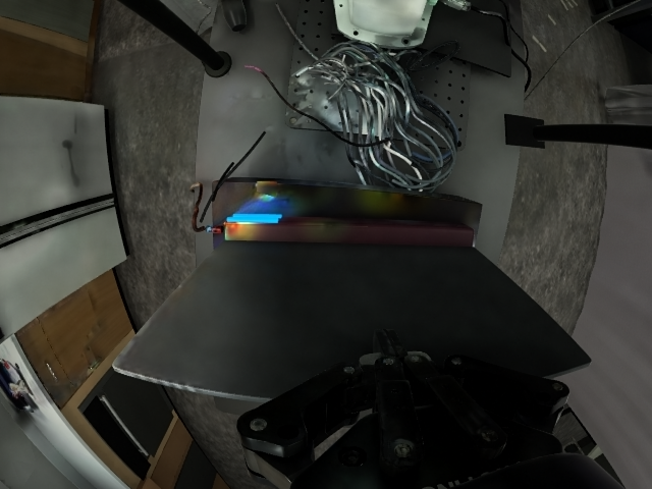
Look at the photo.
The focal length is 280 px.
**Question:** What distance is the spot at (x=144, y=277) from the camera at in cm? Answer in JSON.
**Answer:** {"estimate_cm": 141.5}

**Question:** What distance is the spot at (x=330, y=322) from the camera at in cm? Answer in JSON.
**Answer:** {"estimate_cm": 19.8}

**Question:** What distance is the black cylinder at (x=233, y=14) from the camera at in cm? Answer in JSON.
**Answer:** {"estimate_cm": 34.1}

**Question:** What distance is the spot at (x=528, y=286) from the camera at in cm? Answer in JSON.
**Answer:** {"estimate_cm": 142.3}

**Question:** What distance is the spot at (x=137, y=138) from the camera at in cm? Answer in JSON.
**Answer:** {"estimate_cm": 116.8}

